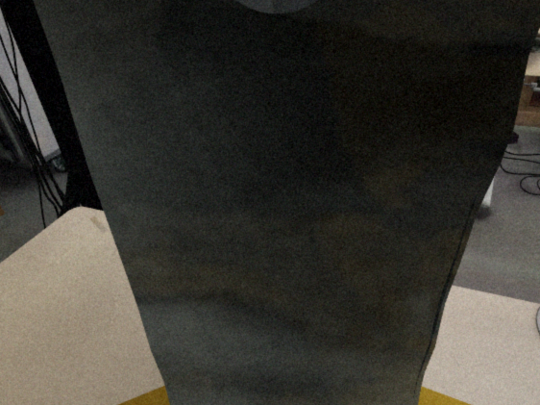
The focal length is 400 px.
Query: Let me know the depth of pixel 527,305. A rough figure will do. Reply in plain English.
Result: Pixel 527,305 lies at roughly 58 centimetres from the camera.
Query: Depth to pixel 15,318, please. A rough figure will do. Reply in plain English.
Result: Seen from the camera, pixel 15,318 lies at a depth of 63 centimetres.
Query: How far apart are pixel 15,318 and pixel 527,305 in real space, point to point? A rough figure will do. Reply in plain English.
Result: The real-world distance between pixel 15,318 and pixel 527,305 is approximately 77 centimetres.
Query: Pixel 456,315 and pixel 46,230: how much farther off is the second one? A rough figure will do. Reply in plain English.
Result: Taking pixel 456,315 as the reference, pixel 46,230 is farther away by 23 centimetres.
